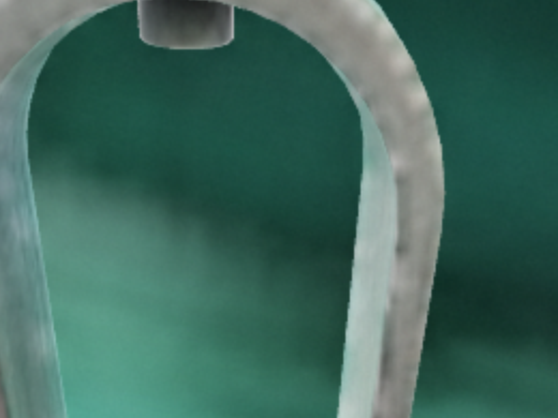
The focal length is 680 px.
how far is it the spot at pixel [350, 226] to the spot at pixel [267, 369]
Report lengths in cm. About 4 cm, straight-line.
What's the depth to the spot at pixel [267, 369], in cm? It's 17 cm away.
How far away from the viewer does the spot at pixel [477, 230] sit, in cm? The depth is 16 cm.
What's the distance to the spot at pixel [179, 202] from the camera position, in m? 0.15 m, roughly.
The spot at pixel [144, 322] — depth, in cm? Maybe 16 cm.
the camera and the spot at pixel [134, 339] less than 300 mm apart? yes
